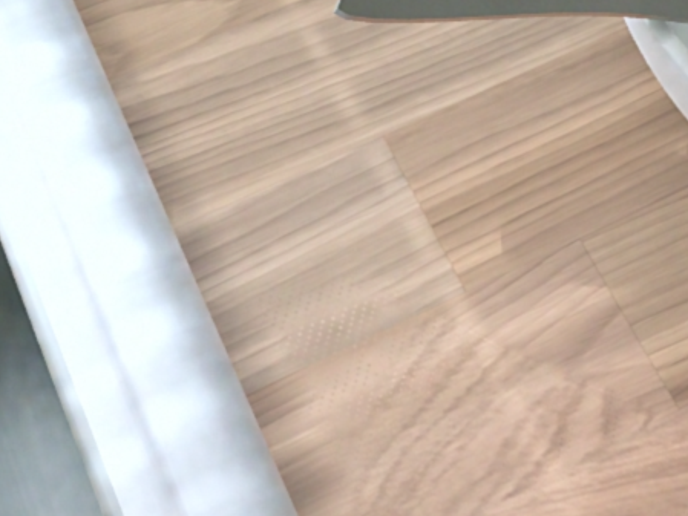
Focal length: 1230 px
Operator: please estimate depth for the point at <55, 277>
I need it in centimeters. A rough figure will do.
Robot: About 32 cm
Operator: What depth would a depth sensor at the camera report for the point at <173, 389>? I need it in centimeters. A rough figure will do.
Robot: About 30 cm
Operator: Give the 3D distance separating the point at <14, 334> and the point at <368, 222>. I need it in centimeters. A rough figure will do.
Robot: About 25 cm
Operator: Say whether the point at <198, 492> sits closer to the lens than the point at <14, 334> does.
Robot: Yes
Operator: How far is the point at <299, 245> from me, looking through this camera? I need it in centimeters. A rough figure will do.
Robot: About 32 cm
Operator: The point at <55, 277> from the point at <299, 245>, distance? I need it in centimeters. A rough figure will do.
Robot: About 6 cm
